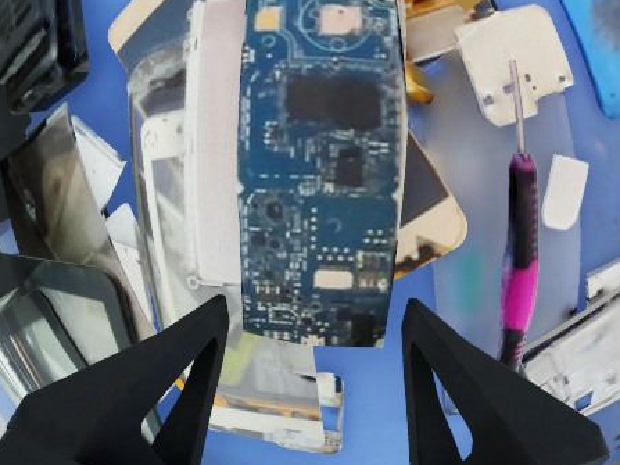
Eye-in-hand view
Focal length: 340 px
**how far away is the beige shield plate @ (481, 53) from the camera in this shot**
10.0cm

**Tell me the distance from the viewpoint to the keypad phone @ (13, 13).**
8.4cm

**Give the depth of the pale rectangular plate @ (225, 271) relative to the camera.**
10.8cm

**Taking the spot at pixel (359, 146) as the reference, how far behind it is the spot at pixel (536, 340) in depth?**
3.6cm

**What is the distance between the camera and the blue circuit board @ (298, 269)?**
10.4cm

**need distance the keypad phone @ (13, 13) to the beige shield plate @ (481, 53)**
19.7cm

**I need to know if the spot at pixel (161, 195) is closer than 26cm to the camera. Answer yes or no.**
yes

